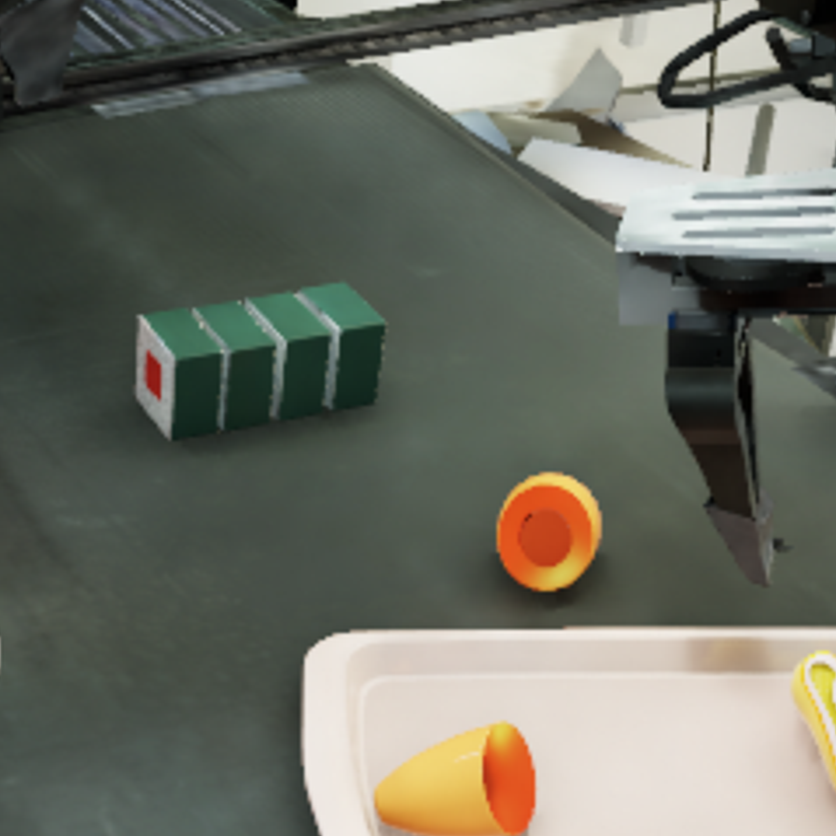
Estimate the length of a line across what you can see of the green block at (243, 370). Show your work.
Real size: about 5.1 cm
Edges: (228, 301), (256, 426)
Apparent size = sqrt((256 - 228)^2 + (426 - 301)^2) = 128 px
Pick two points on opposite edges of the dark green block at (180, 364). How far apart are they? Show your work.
Real size: about 5.3 cm
Edges: (180, 307), (180, 439)
Apparent size = 439 - 307 = 132 px
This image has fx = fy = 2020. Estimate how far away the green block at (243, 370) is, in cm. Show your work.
Distance = focal length * real size / apparent size = 2020 * 5.1 / 128 = 80.5 cm
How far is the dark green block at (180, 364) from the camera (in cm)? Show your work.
Distance = focal length * real size / apparent size = 2020 * 5.3 / 132 = 81.1 cm
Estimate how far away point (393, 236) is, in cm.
95.6
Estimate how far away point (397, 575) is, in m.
0.729
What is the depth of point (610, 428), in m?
0.816
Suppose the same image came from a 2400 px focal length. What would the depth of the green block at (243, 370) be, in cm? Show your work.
Distance = focal length * real size / apparent size = 2400 * 5.1 / 128 = 95.6 cm
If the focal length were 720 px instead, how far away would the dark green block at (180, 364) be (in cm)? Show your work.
Distance = focal length * real size / apparent size = 720 * 5.3 / 132 = 28.9 cm
